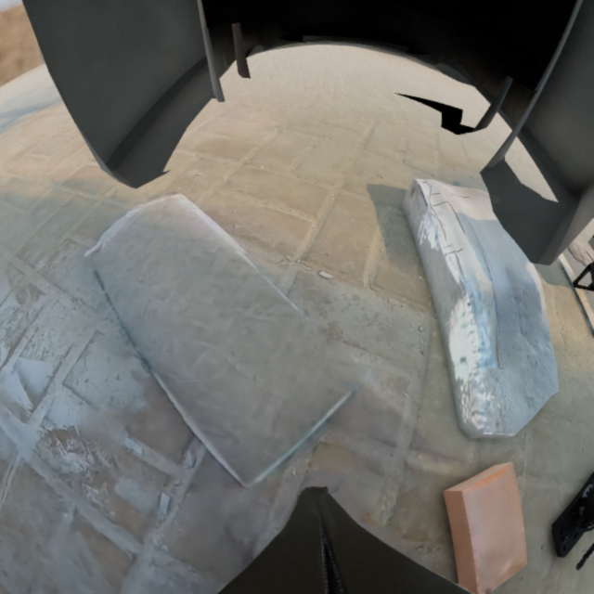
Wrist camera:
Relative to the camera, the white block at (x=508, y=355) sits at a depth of 0.33 m.
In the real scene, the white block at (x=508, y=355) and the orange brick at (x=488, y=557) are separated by 0.26 m, point to point.
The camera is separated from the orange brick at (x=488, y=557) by 0.17 m.
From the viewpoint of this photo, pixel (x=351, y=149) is 0.66 m away.
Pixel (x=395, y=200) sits 0.55 m from the camera.
